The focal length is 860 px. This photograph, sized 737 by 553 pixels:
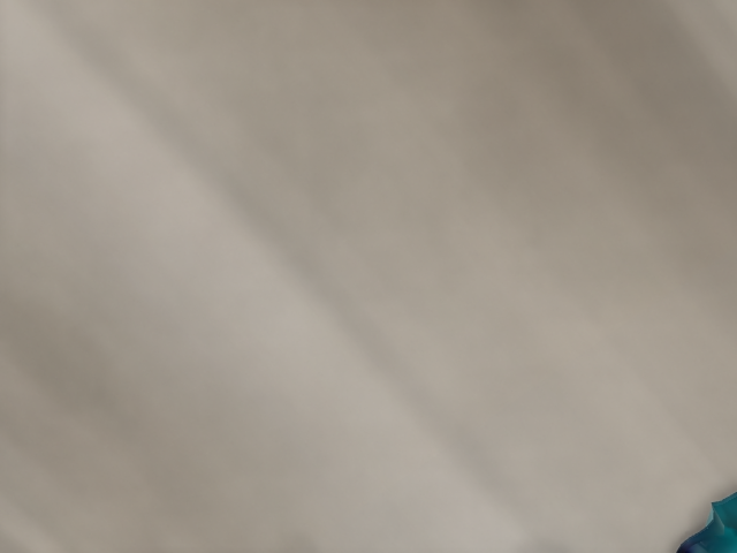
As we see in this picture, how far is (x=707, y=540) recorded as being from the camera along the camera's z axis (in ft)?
0.564

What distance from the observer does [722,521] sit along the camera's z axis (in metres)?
0.170

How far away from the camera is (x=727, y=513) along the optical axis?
17.1cm

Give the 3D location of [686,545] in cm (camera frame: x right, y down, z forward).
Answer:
(6.5, 5.5, 17.4)

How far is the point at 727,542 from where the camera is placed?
0.170m

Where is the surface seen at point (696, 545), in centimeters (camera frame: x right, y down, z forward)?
(6.6, 5.4, 17.3)

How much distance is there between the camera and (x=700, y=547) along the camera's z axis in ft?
0.568

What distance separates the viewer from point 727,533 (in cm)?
16.9

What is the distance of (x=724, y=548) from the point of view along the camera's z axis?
0.171m

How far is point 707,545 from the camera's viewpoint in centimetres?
17.2

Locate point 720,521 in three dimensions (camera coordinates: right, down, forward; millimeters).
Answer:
(70, 49, 170)

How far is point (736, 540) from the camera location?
0.169m
